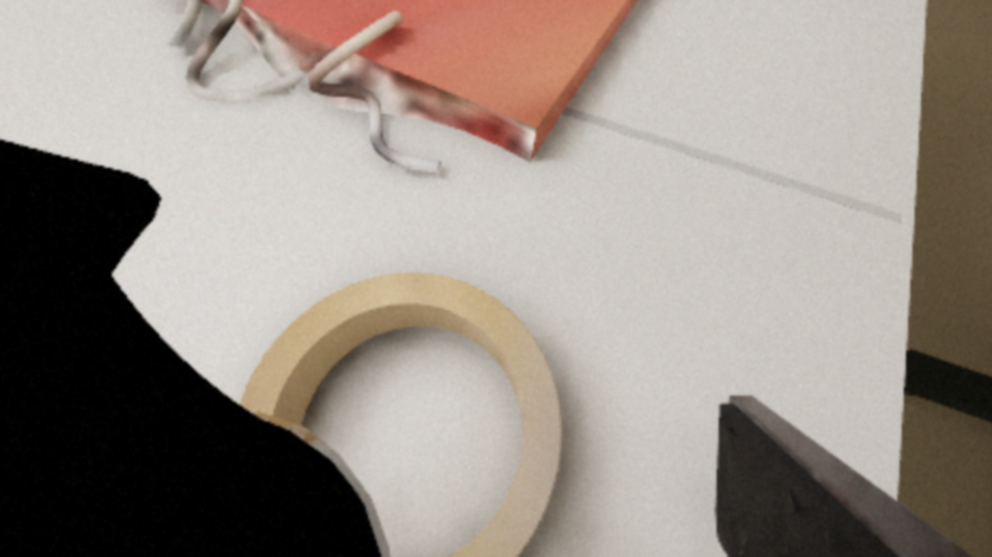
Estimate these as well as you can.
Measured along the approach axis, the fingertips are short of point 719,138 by 15.4 centimetres.
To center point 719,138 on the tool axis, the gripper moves 10.4 centimetres right and 7.3 centimetres up.
